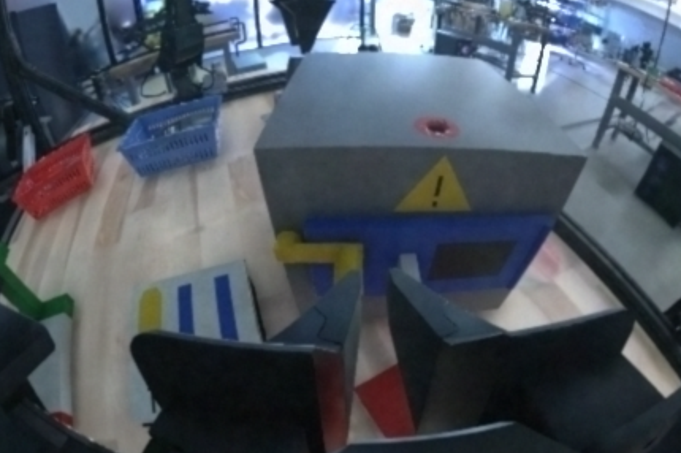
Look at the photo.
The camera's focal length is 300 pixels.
**How far the fingers are from the blue basket at 213,135 in cm? Roughly is fine. Number only.**
33

**Side offset from my fingertips to point 83,235 in cm? Roughly is fine. Number only. Count right as positive.**
-35

**how much distance between gripper fingers and point 160,182
(in cm) Roughly is fine. Number only.**
37

**Tell me how much farther the gripper must advance to line up with point 414,268. (in cm) Roughly is fine. Number only.**
4

**So is point 414,268 left of the fingers, or right of them?**
right

